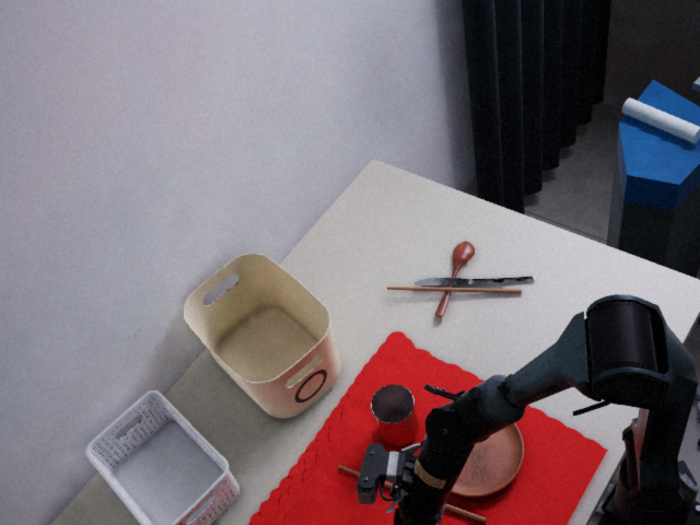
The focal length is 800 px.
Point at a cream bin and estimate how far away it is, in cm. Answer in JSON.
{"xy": [299, 366], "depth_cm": 122.3}
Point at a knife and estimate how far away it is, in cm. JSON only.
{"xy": [442, 280], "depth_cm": 142.5}
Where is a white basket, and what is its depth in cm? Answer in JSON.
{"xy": [177, 485], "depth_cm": 127.6}
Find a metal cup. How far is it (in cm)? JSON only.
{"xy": [392, 404], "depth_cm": 126.2}
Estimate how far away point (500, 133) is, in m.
2.04
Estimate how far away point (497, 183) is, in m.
2.16
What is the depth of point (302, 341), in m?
1.41
